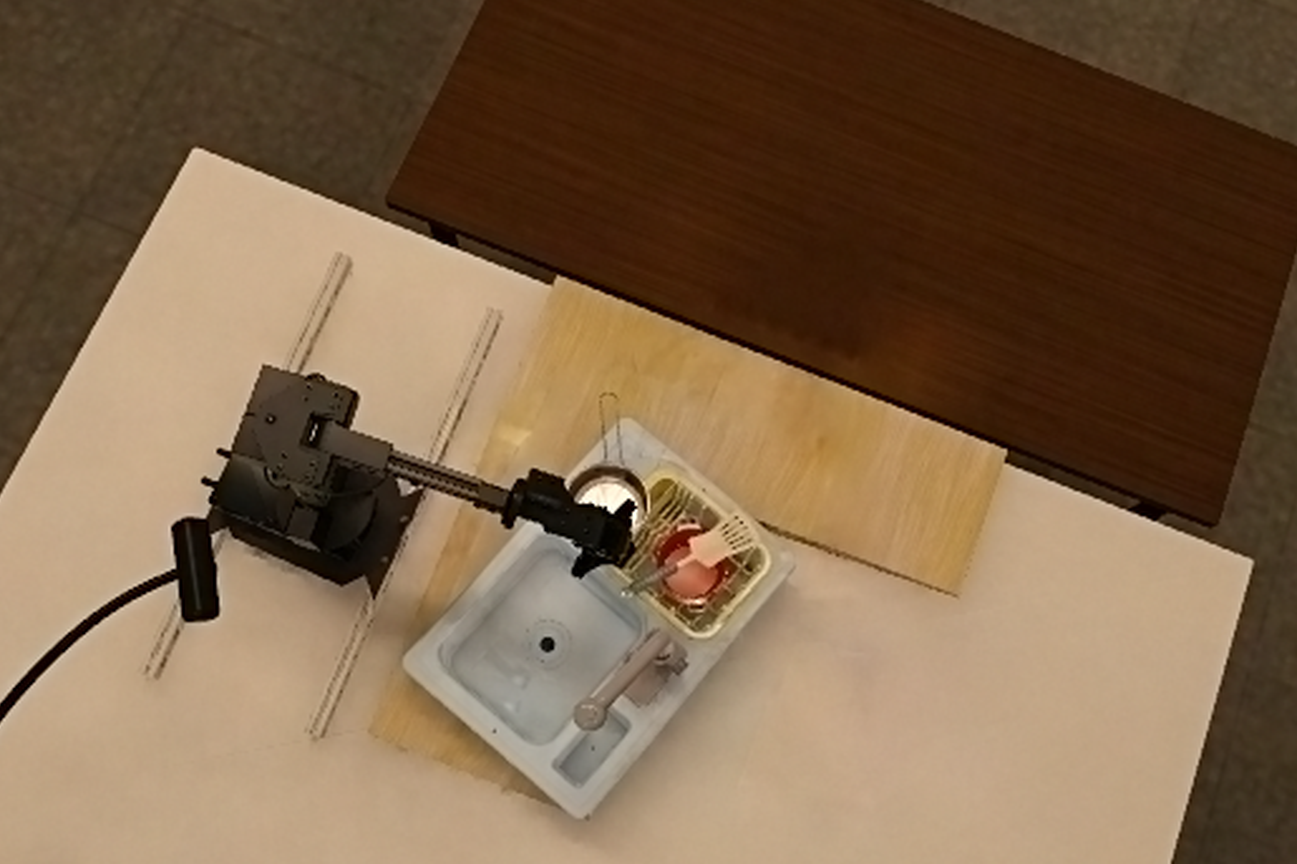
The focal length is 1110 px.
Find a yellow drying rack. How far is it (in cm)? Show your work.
Location: (666, 479)
Edge pixels: (615, 576), (696, 486)
Size in the image = √((696 − 615)² + (576 − 486)²) = 121 px
Real size ≈ 14.4 cm
Depth = focal length × real size / size in the image = 1110 × 14.4 / 121 = 132.1 cm
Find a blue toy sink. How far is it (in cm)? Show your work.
Location: (532, 620)
Edge pixels: (512, 536), (691, 692)
Size in the image = √((691 − 512)² + (692 − 536)²) = 237 px
Real size ≈ 27.6 cm
Depth = focal length × real size / size in the image = 1110 × 27.6 / 237 = 129.3 cm
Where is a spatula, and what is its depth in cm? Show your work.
Location: (706, 552)
Edge pixels: (619, 590), (753, 523)
Size in the image = √((753 − 619)² + (590 − 523)²) = 150 px
Real size ≈ 17.6 cm
Depth = focal length × real size / size in the image = 1110 × 17.6 / 150 = 130.2 cm
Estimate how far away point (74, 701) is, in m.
1.310
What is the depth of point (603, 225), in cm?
150.6
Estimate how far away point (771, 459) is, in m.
1.423
